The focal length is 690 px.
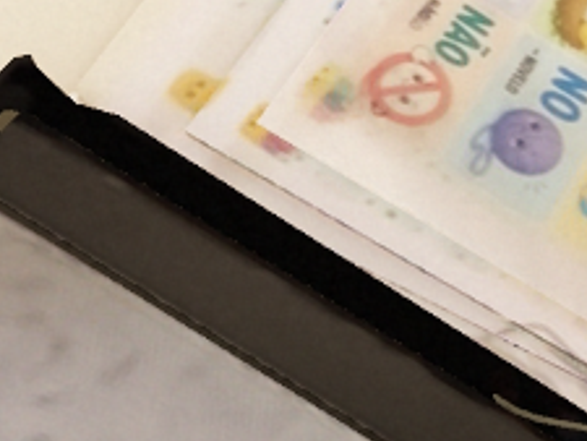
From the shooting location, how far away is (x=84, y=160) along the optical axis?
249 mm

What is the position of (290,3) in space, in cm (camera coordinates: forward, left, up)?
(32.0, -0.1, 9.9)

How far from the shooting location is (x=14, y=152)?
9.81 inches

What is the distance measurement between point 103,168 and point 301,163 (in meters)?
0.08

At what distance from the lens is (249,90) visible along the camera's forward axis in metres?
0.31

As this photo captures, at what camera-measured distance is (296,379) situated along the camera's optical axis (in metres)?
0.23

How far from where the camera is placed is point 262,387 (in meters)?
0.18

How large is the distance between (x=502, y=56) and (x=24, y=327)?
22.9 cm

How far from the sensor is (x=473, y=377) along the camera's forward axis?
0.778 feet

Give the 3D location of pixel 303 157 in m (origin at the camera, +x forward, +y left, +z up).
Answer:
(0.297, -0.007, 0.027)

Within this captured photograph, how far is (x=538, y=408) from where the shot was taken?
0.23 metres

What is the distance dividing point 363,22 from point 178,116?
0.09 meters

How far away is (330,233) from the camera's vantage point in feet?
0.96

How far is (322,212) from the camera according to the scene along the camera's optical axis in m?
0.29

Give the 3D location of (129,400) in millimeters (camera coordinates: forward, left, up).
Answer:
(185, 39, -45)
